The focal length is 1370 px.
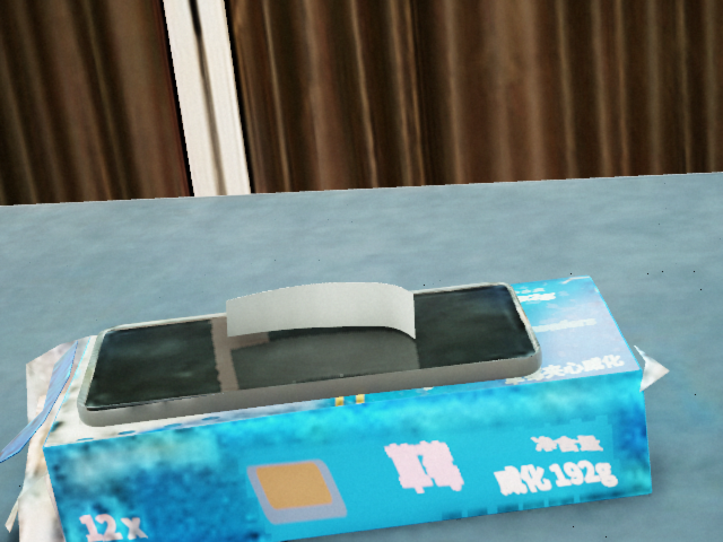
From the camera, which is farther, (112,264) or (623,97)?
(623,97)

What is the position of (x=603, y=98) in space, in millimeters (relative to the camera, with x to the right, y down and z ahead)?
(232, -165, 1312)

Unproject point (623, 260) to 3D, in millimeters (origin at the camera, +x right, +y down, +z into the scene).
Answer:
(133, -5, 697)

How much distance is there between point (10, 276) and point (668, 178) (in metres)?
0.384

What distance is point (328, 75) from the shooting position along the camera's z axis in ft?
4.272

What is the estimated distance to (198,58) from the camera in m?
1.291

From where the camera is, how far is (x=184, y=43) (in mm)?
1287

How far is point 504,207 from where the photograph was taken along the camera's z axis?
2.596ft

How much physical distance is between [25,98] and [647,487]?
3.343ft

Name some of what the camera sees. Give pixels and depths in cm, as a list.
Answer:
- black smartphone [197, 382]: 49.3 cm
- curved strip [290, 305]: 51.9 cm
- blue box [385, 465]: 48.4 cm

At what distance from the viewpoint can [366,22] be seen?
1285 mm

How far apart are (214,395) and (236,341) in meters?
0.044

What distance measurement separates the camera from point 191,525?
484 millimetres

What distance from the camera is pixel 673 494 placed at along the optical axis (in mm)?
489

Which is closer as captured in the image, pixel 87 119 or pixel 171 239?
pixel 171 239

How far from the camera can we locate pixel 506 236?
747mm

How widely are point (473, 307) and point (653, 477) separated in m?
0.093
